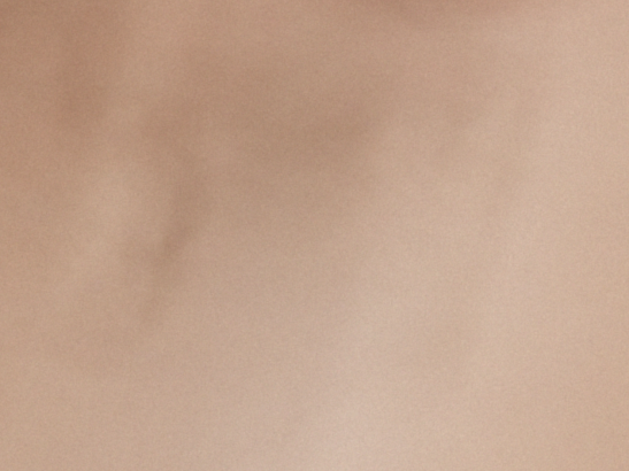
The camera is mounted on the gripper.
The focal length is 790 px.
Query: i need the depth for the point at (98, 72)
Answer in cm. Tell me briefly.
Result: In this image, the depth of the point at (98, 72) is roughly 26.6 centimetres.
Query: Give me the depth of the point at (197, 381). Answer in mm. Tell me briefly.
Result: In camera coordinates, the point at (197, 381) has a depth of 270 millimetres.
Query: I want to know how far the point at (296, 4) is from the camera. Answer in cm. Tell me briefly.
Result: In this image, the depth of the point at (296, 4) is roughly 27.2 centimetres.
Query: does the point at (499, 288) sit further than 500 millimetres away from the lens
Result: no
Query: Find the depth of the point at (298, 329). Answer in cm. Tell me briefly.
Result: The point at (298, 329) has a depth from the camera of 27.3 centimetres.
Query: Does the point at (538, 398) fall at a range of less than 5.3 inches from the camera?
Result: no
